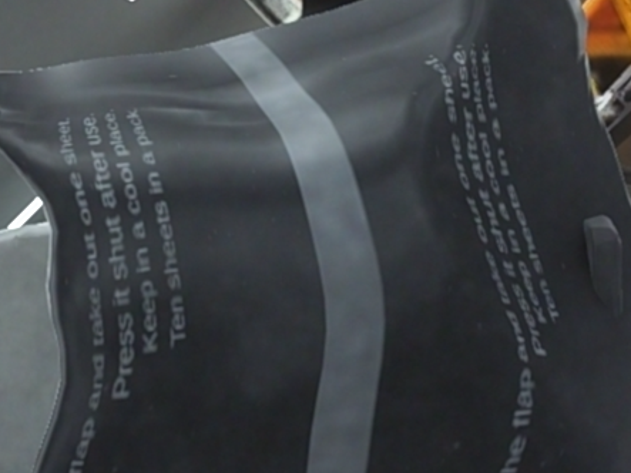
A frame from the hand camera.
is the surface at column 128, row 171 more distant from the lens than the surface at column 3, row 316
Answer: no
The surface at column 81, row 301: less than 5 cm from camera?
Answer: no
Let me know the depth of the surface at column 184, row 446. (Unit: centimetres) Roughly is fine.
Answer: about 9 cm
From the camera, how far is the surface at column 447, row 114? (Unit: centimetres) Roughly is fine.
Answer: about 10 cm
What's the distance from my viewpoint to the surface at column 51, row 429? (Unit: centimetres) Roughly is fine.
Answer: about 9 cm
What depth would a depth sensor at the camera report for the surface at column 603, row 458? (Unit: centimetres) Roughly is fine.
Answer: about 9 cm
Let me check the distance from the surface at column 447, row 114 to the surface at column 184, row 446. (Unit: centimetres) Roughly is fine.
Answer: about 5 cm
